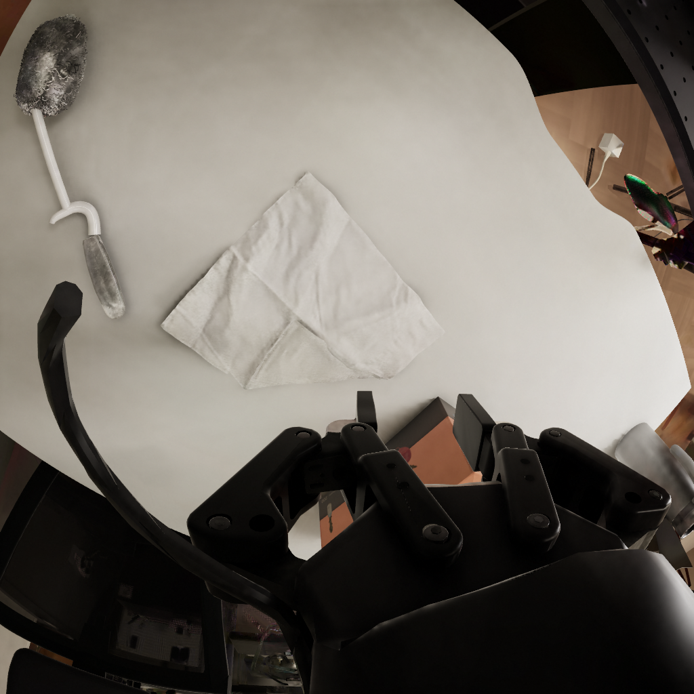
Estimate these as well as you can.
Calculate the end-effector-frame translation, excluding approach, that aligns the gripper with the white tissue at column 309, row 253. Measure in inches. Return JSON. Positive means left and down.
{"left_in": 2.6, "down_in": -3.0}
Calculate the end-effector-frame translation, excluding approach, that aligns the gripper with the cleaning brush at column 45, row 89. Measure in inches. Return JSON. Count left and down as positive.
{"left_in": 11.3, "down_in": -9.5}
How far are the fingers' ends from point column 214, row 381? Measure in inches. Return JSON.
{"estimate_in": 10.6}
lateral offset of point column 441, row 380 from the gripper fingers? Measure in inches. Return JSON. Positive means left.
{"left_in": -3.0}
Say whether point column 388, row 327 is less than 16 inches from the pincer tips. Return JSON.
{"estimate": true}
